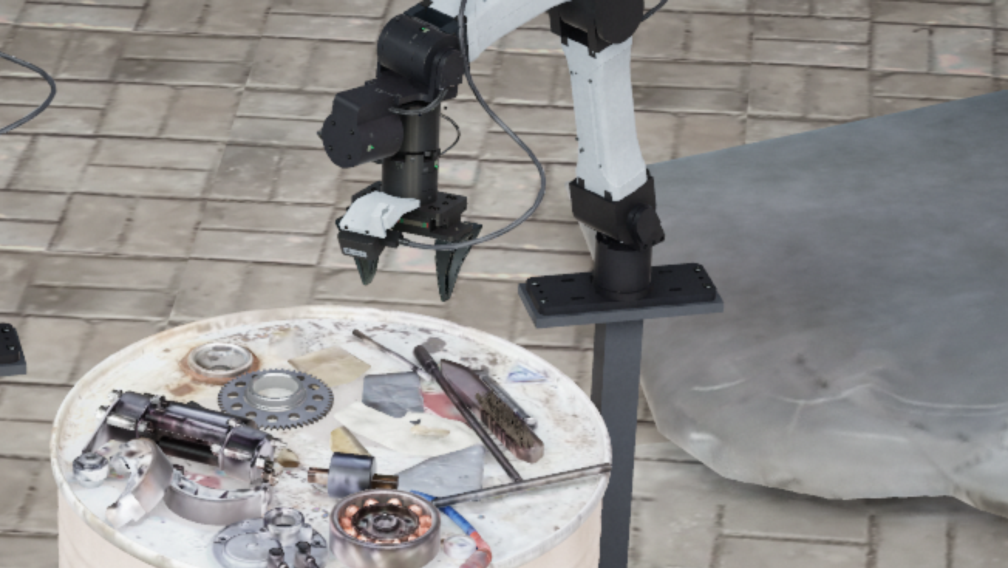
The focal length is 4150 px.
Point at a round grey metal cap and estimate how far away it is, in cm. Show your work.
Position in the image: (249, 358)
Edges: (189, 359), (251, 359)
Size in pixels = 251 - 189 = 62 px
Real size ≈ 6.5 cm
Distance from the camera = focal length * real size / size in pixels = 4150 * 6.5 / 62 = 435.1 cm
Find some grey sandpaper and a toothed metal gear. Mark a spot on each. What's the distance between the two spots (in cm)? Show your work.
Grey sandpaper: at (379, 396), depth ≈ 429.3 cm
Toothed metal gear: at (260, 406), depth ≈ 426.3 cm
Difference in the image plane ≈ 12.2 cm
Depth difference = 429.3 - 426.3 = 3.0 cm
Straight-line distance = sqrt(difference in the image plane^2 + depth difference^2) = sqrt(12.2^2 + 3.0^2) = 12.6 cm
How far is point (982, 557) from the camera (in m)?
5.700
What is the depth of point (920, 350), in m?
5.871
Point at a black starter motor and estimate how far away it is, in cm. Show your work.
Position in the image: (226, 435)
Edges: (96, 419), (274, 451)
Size in pixels = sqrt((274 - 96)^2 + (451 - 419)^2) = 181 px
Real size ≈ 18.5 cm
Distance from the camera = focal length * real size / size in pixels = 4150 * 18.5 / 181 = 424.2 cm
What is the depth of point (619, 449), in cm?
458.7
